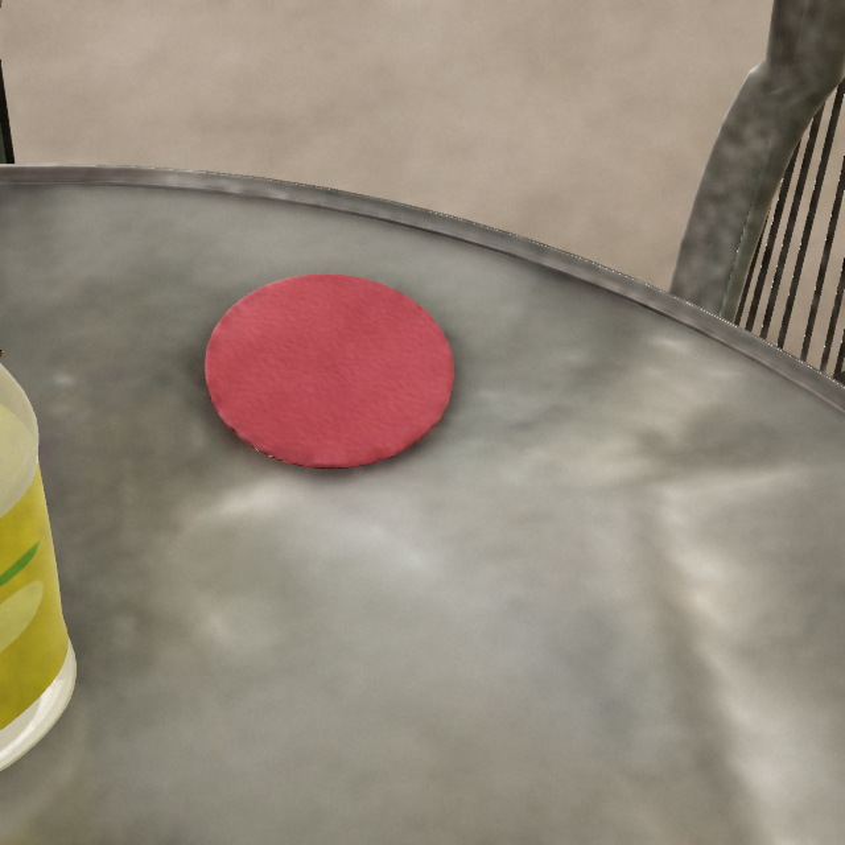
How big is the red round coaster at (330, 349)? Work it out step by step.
Real span ≈ 8.8 cm
Edge pixels: (204, 371), (453, 371)
Span in the image = 453 - 204 = 249 px
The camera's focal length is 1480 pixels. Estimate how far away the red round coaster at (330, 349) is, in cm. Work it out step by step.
Depth = focal length * real span / span in the image = 1480 * 8.8 / 249 = 52.3 cm
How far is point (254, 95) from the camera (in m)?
1.760
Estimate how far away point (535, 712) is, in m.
0.451
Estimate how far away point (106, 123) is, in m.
1.701
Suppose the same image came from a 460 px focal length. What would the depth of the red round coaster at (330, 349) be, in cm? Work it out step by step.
Depth = focal length * real span / span in the image = 460 * 8.8 / 249 = 16.3 cm
